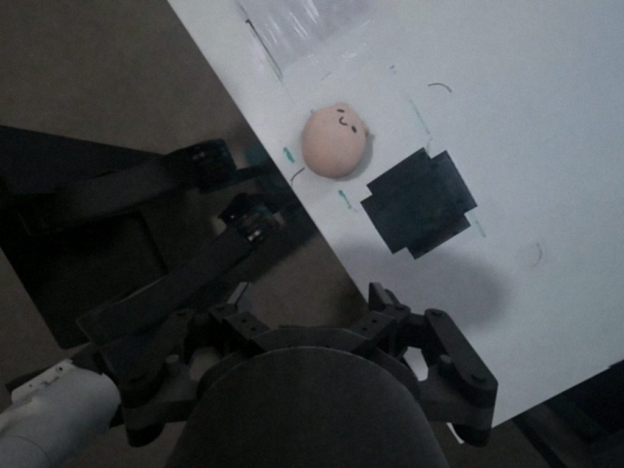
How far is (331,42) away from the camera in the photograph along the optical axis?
387 millimetres

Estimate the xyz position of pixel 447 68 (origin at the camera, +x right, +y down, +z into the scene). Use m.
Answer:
(0.198, -0.242, 0.393)

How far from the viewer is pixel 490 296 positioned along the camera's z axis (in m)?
0.462

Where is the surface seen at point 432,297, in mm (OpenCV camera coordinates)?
(208, 108, 462)

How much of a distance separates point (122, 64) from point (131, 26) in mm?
144

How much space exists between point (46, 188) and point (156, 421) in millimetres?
711

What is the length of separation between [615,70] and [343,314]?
111.6 centimetres

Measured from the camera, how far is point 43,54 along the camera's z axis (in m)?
1.057

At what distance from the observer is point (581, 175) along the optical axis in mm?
423

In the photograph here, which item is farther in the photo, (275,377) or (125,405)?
(125,405)

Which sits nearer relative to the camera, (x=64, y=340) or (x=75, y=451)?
(x=75, y=451)

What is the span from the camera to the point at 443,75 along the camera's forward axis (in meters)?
0.395

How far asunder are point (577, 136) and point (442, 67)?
23.6cm

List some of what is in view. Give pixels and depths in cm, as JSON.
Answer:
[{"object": "round toy", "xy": [345, 138], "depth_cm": 33.6}]

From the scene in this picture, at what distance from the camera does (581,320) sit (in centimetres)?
47.1

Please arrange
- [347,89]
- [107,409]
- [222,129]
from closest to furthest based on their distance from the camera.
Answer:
[347,89]
[107,409]
[222,129]

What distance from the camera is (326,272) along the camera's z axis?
1232 millimetres

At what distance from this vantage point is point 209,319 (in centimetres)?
14.8
